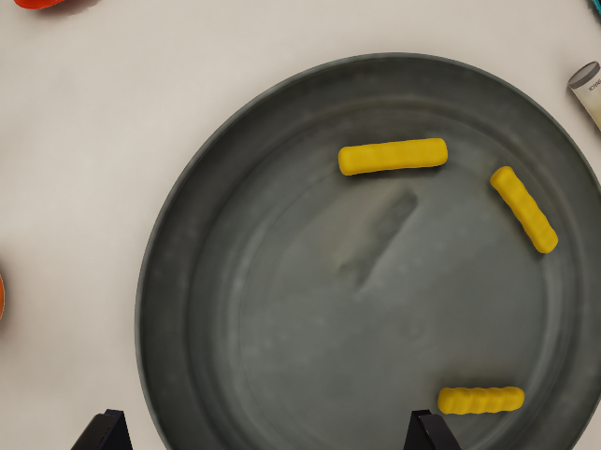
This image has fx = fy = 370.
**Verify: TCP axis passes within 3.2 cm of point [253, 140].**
no

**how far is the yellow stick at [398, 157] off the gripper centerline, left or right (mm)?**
The left-right offset of the yellow stick at [398, 157] with respect to the end effector is 57 mm right.

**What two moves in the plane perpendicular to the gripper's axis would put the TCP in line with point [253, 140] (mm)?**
The in-plane displacement from the gripper axis to point [253, 140] amounts to 7 mm left and 77 mm up.

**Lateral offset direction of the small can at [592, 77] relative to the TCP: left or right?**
Compared with the jaws, the small can at [592, 77] is off to the right.

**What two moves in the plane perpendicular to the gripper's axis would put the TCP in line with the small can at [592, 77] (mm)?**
The sideways and vertical offset from the gripper's axis to the small can at [592, 77] is 193 mm right and 137 mm up.

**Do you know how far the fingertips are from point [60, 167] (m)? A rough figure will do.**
Point [60, 167] sits 0.17 m from the gripper's fingertips.

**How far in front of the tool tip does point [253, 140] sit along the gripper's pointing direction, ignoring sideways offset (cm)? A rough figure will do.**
In the pointing direction, the distance still to close between the jaws and point [253, 140] is 8 cm.

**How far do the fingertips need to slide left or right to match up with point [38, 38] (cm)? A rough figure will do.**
The lateral offset of point [38, 38] from the gripper fingertips is 15 cm left.

